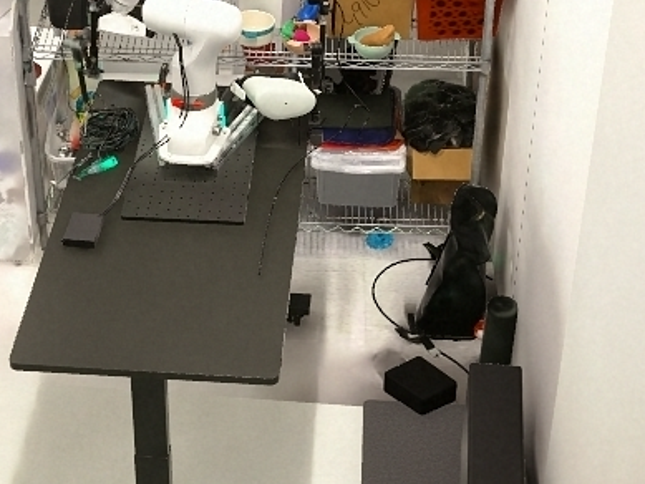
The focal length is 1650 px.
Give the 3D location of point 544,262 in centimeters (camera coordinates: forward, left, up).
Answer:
(421.0, -56.6, -5.3)

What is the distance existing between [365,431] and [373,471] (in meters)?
0.156

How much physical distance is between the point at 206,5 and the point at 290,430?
1.259 meters

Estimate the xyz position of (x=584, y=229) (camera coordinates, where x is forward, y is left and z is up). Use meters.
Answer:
(3.661, -0.581, 0.028)

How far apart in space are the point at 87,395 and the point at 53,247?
0.833 m

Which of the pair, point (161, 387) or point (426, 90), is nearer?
point (161, 387)

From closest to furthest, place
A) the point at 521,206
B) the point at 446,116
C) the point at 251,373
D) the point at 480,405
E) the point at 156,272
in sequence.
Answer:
the point at 251,373 → the point at 156,272 → the point at 480,405 → the point at 521,206 → the point at 446,116

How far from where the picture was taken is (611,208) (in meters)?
3.368

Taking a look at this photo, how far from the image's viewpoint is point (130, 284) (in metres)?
3.886

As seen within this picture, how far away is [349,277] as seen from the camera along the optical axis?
5171 millimetres

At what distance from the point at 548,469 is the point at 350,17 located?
150.4cm

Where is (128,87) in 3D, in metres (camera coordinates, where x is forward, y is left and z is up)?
(4.579, 0.538, 0.430)

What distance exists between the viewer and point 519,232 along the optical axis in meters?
4.653

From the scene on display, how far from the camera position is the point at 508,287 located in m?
4.881

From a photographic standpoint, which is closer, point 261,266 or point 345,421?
point 261,266

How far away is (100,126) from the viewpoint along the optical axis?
4371 mm

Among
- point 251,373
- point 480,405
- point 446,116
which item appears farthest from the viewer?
point 446,116

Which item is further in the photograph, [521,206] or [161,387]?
[521,206]

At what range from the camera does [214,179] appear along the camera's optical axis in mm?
4213

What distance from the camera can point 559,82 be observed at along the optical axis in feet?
13.139

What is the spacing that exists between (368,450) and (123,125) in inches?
43.73

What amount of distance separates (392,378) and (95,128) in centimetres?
110.4

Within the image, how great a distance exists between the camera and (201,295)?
385.8 centimetres
